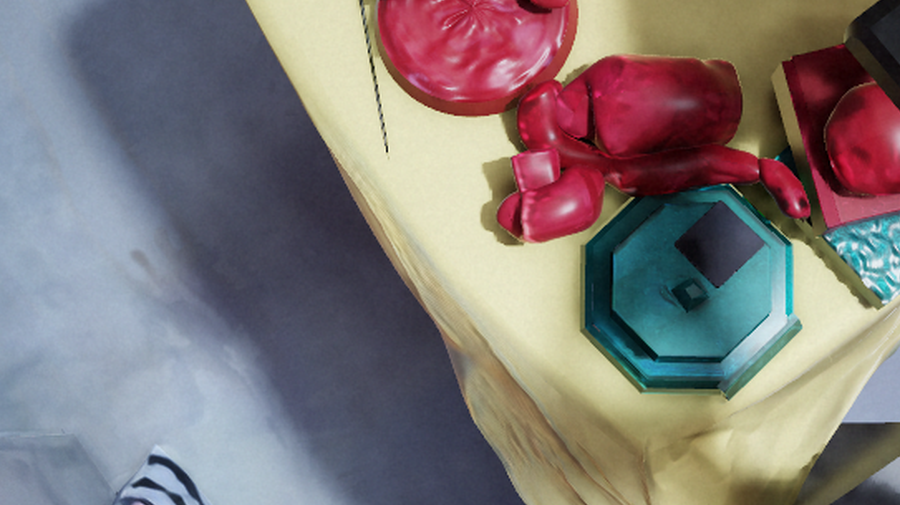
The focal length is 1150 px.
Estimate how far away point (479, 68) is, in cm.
79.1
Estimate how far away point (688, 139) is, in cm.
74.7
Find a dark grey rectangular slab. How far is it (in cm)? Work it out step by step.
Location: (718, 234)
Endpoints: (695, 268), (742, 221)
Span in pixels = sqrt((742 - 695)^2 + (268 - 221)^2) = 66 px
True span ≈ 4.2 cm
Depth = focal length * true span / span in pixels = 1150 * 4.2 / 66 = 73.2 cm
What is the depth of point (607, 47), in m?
0.802
